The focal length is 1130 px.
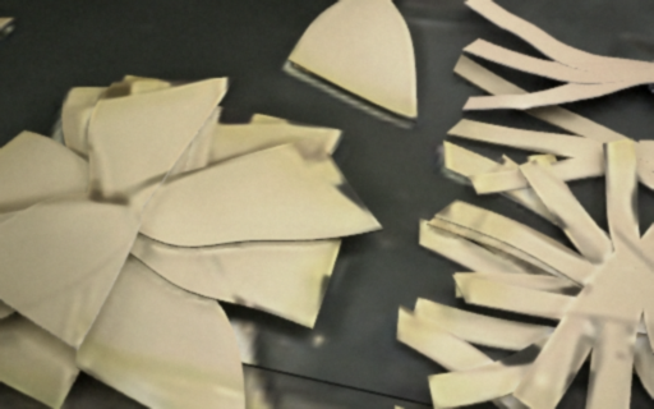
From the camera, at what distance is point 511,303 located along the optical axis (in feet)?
1.681

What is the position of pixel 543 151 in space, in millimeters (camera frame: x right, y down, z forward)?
(113, -28, 587)

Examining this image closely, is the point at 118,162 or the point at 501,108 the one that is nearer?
the point at 118,162

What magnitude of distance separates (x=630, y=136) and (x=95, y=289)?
294mm

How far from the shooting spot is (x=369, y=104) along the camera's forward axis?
616mm

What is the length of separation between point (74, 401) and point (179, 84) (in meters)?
0.196

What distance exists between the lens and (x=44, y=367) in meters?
0.487

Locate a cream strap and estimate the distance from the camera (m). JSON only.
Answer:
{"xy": [585, 263], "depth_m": 0.530}

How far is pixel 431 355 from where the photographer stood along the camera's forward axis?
0.496 metres

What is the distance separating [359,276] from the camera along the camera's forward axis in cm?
53.2

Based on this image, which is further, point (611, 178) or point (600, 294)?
point (611, 178)

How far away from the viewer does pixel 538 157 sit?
58.6 cm

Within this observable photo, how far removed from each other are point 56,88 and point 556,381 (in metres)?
0.315

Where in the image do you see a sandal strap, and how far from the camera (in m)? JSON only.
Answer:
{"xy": [583, 70], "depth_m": 0.621}

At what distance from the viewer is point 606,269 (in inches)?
20.69

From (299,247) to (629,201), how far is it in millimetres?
166

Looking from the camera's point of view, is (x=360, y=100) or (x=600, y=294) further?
(x=360, y=100)

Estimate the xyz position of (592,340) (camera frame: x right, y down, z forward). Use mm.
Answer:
(117, 60, 496)

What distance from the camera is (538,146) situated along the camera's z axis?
0.589 m
